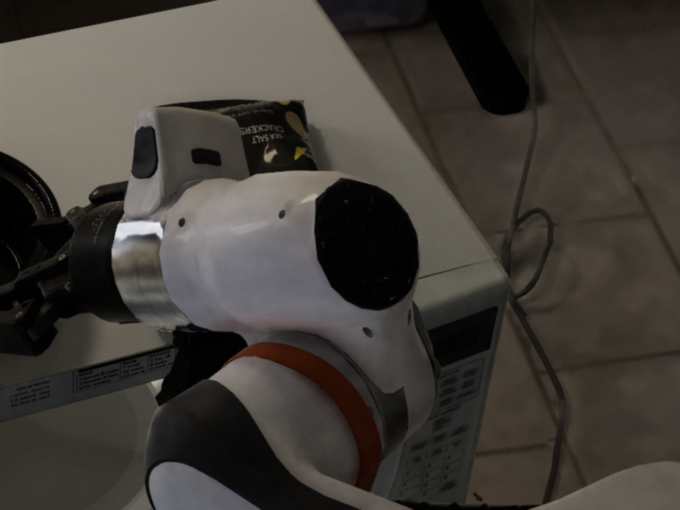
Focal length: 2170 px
<question>Where along the depth axis is the spot at [280, 201], counting from the camera? Measure in inches.</question>
<answer>45.3</answer>
<question>camera-to-spot at [40, 137] minus camera-to-spot at [260, 323]? Measure in inches.</question>
<answer>18.4</answer>
<question>How far is the spot at [260, 323] located from the spot at [405, 214]? Measure in inches.</question>
<answer>3.9</answer>
